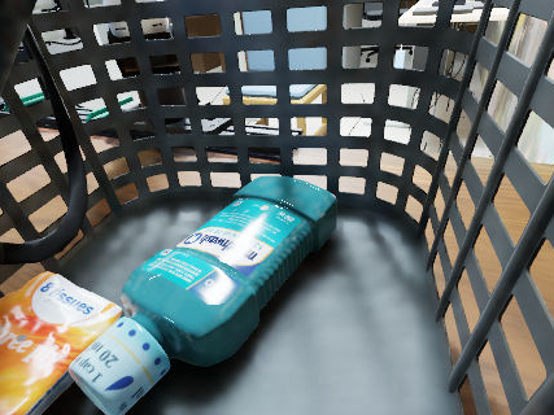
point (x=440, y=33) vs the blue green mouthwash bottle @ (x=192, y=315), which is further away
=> point (x=440, y=33)
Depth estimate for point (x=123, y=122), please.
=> 26.6 cm
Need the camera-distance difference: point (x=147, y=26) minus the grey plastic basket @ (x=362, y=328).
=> 19.8 cm
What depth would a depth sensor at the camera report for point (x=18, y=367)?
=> 14.7 cm
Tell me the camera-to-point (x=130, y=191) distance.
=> 39.7 cm
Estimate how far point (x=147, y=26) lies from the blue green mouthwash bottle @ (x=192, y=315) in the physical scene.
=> 35.6 cm
